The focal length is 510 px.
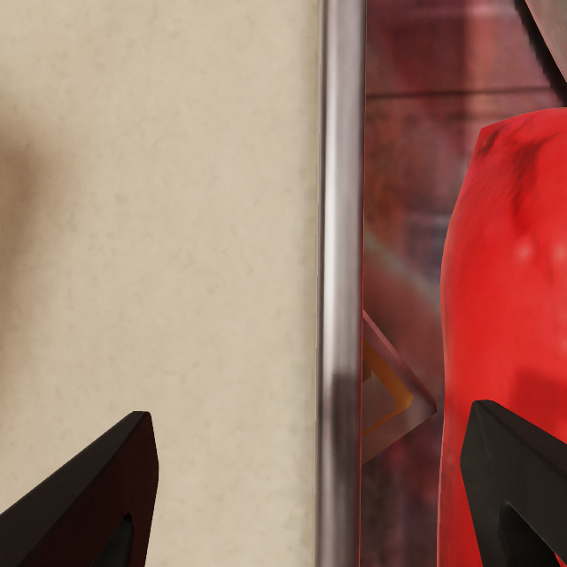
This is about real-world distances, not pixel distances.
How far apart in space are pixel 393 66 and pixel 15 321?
27.0cm

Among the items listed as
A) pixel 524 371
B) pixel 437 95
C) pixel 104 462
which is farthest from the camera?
pixel 437 95

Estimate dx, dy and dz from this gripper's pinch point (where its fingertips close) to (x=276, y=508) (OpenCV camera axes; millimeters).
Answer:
(-6, 53, 94)

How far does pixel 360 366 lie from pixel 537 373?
0.155 feet

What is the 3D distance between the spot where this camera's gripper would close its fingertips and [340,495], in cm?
7.9

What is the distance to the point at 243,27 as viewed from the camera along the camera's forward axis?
179 millimetres

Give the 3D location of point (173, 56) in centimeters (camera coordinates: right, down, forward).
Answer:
(-4.0, -8.2, 18.3)

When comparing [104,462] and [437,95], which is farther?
[437,95]

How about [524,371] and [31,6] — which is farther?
[31,6]

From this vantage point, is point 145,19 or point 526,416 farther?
point 145,19

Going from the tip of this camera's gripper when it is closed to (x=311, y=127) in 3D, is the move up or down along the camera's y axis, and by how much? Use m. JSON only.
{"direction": "up", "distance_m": 0.079}

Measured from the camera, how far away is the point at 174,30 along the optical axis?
0.600 feet

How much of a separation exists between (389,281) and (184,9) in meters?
0.205

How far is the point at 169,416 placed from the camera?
0.183 meters

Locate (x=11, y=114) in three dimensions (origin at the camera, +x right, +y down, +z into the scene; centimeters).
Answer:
(-10.4, -6.4, 19.4)

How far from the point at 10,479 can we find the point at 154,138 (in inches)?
5.50

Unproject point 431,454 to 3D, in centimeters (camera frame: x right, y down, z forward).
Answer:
(9.5, 10.9, 32.5)

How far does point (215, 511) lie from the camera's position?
0.592 ft

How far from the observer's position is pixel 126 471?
68 millimetres

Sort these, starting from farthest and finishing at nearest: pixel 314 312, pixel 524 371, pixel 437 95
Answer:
1. pixel 437 95
2. pixel 314 312
3. pixel 524 371

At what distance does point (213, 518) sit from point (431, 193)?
236 mm

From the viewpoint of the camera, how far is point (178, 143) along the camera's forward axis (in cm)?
18.3

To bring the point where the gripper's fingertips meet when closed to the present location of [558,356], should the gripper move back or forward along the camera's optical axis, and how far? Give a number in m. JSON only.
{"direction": "forward", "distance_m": 0.047}

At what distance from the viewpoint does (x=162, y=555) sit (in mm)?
184

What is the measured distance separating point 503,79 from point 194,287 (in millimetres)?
255

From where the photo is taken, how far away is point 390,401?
0.199 m

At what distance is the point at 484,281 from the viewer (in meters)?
0.149
